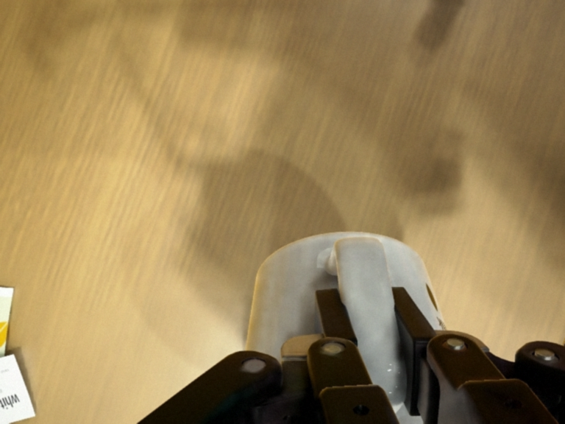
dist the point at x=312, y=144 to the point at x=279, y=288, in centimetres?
Best guess: 12 cm.
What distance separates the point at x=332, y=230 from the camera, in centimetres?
Maybe 30 cm.
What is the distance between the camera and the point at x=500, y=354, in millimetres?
I'd estimate 297 mm.
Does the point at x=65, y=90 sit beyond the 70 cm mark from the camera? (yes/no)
no
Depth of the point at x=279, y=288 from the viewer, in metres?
Depth: 0.21 m.
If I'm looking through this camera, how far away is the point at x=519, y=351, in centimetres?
Estimated at 12 cm.
